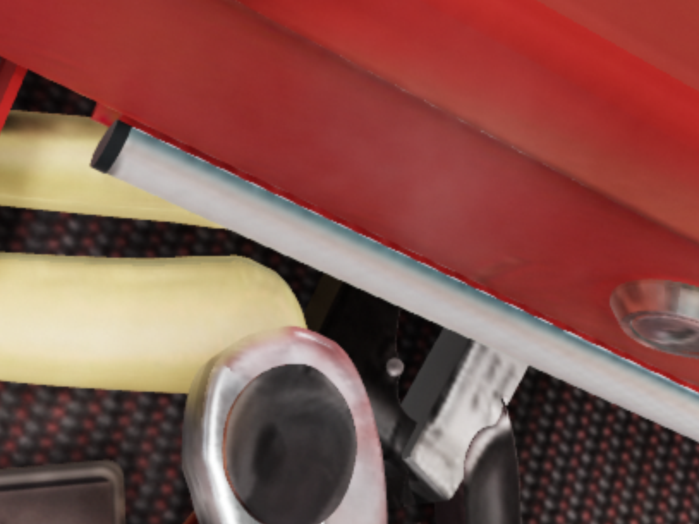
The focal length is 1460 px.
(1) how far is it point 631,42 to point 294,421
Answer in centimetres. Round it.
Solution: 12 cm or so.
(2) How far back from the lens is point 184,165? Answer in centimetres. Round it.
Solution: I'd estimate 21 cm.
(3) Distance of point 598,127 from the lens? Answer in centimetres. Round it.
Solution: About 17 cm.
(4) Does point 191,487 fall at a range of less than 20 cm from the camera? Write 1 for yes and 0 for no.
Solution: 0
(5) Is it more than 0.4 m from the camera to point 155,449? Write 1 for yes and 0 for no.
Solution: 0
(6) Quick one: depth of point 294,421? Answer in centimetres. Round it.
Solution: I'd estimate 25 cm.
